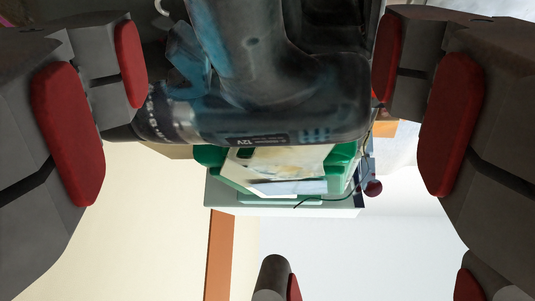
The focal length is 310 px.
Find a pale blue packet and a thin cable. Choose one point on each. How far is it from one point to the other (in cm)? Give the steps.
Pale blue packet: pixel (294, 186), depth: about 64.3 cm
Thin cable: pixel (365, 156), depth: about 75.1 cm
Difference across the image: about 18.9 cm
Depth difference = 75.1 - 64.3 = 10.8 cm
Straight-line distance = sqrt(difference across the image^2 + depth difference^2) = sqrt(18.9^2 + 10.8^2) = 21.8 cm
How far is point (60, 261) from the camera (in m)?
1.59
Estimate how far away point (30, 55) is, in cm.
6.1
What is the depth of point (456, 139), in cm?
6.2
